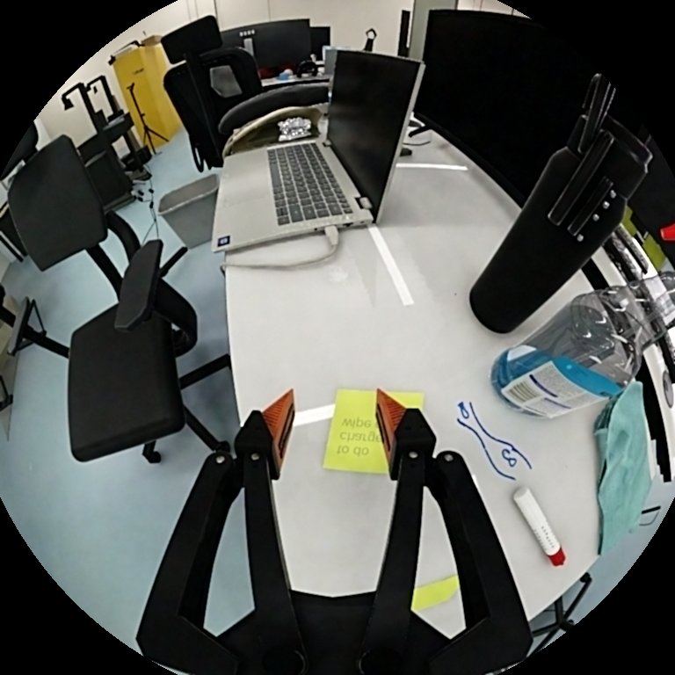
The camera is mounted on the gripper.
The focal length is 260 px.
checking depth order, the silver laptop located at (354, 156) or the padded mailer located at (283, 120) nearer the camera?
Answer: The silver laptop
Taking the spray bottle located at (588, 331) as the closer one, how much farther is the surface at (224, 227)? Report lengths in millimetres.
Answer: 205 millimetres
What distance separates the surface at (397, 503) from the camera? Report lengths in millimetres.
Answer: 90 millimetres
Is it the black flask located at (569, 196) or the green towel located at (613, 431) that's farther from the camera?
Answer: The green towel
